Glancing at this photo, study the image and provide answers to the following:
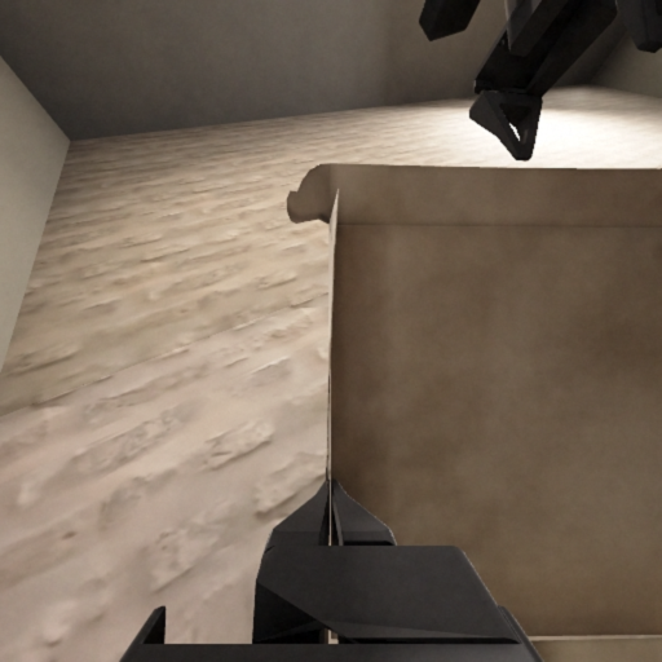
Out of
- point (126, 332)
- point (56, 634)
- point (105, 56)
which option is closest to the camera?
point (56, 634)

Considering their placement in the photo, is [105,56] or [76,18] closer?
[76,18]

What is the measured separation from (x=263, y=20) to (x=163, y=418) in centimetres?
178.5

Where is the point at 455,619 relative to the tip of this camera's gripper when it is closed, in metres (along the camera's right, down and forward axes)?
(0.032, -0.038, -0.090)

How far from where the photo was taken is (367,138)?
1.116 metres

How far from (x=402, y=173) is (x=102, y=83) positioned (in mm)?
1654

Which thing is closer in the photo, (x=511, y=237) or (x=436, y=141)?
(x=511, y=237)

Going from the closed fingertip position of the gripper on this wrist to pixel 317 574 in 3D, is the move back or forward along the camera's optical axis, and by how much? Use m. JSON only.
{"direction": "back", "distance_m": 0.079}

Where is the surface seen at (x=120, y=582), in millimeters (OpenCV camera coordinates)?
(-271, 324, 255)

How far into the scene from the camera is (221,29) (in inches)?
36.80

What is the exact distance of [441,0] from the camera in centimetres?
15.0

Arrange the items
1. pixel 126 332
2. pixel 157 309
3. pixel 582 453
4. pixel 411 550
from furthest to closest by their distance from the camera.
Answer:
pixel 157 309 → pixel 126 332 → pixel 582 453 → pixel 411 550

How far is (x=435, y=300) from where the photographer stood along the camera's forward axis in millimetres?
172

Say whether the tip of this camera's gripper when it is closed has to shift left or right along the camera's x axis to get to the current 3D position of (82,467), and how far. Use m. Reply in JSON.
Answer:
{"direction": "left", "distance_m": 0.396}

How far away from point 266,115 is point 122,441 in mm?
1761

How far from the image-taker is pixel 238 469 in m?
0.320

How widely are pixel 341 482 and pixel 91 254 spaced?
0.880 m

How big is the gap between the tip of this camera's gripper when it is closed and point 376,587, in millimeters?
90

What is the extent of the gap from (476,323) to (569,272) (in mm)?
98

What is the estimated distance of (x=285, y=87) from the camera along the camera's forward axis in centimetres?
117.1

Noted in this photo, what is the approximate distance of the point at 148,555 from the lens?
26.8 centimetres

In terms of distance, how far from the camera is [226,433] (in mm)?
345

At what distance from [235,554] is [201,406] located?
0.724ft

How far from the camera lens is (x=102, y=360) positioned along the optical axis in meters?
0.410

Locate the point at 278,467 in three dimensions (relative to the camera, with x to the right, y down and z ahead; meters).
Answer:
(-0.085, 0.223, 0.323)

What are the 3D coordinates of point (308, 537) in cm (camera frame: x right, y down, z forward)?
(-0.8, 7.5, 7.2)
